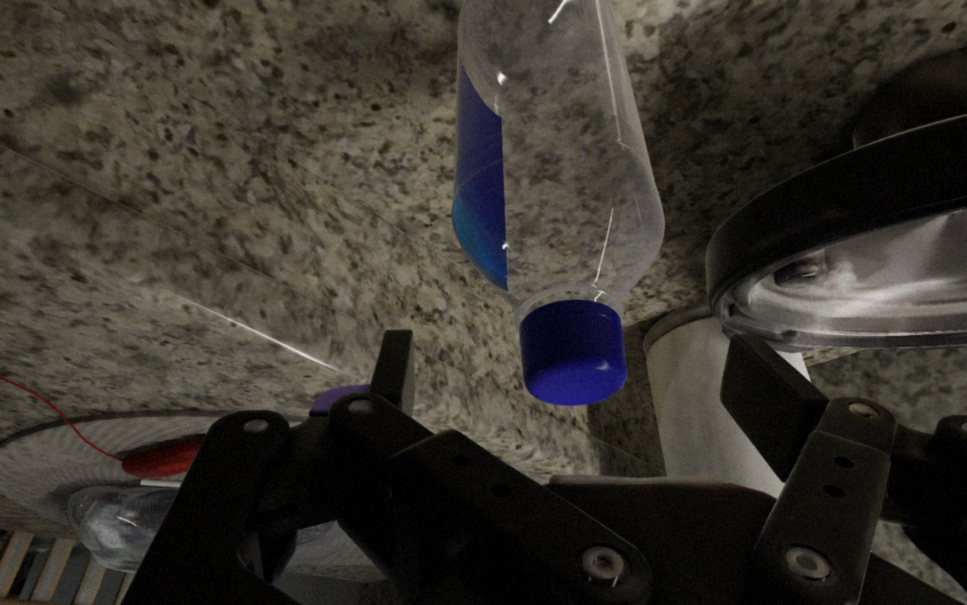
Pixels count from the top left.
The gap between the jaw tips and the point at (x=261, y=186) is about 20.4 cm.
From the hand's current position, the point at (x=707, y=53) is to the right.
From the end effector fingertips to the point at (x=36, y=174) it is 20.2 cm.
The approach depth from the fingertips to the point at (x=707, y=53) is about 13.8 cm.
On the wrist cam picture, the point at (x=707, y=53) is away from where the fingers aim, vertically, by 8.5 cm up.
